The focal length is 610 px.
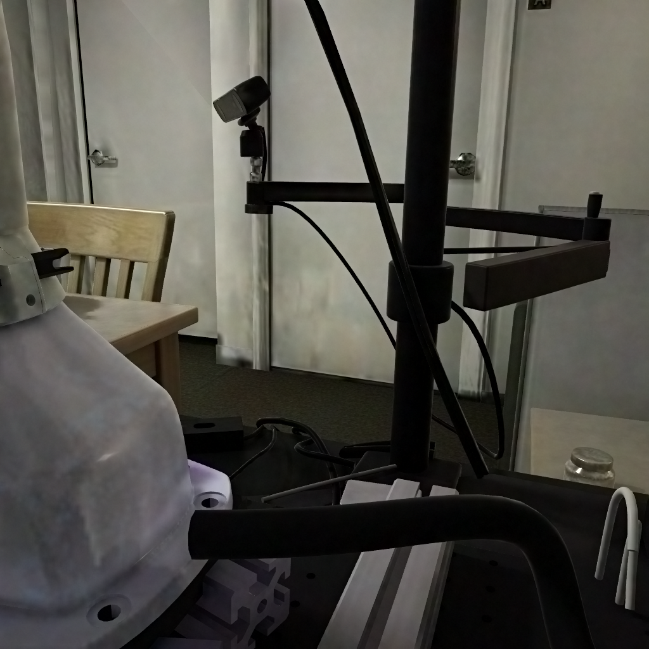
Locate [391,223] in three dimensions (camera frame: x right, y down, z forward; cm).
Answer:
(4.5, -6.8, 41.5)

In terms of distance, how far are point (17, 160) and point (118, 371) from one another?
0.349 ft

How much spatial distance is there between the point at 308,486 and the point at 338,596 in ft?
0.362

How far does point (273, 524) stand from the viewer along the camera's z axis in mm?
243

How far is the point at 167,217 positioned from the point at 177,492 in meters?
0.890

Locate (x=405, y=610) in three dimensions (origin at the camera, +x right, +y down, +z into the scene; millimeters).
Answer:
(36, 127, 272)

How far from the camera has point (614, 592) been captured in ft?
1.197

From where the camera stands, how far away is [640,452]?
1219 mm

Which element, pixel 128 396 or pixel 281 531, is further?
pixel 128 396

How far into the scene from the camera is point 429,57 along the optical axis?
0.404 m

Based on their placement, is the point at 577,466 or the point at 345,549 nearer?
the point at 345,549

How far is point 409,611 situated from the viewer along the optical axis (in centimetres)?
27.2

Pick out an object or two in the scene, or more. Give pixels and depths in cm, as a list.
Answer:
- black slotted bar [219, 434]: 54.0 cm

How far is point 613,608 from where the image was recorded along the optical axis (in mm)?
352

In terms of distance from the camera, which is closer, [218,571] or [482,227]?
[218,571]

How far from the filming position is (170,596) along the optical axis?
0.813ft

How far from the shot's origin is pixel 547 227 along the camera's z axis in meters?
0.617

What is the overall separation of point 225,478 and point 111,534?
92 mm
